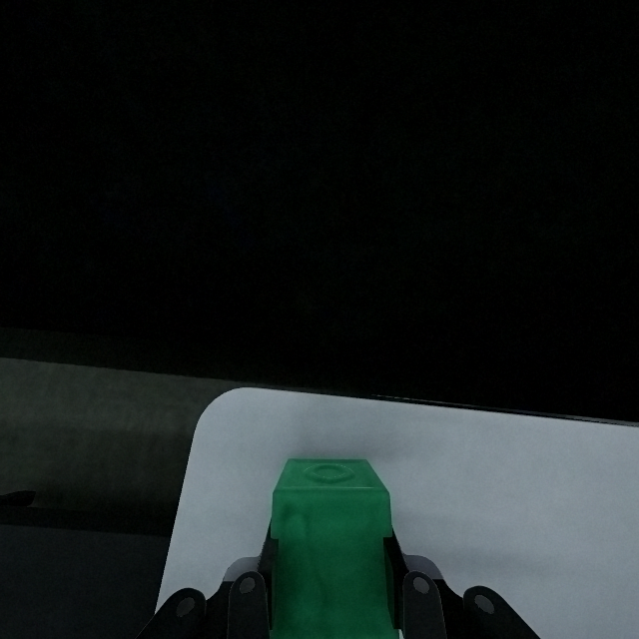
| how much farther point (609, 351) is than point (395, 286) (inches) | 9.5 |
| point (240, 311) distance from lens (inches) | 18.7 |
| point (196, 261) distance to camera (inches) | 11.4 |
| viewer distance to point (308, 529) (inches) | 4.1 |
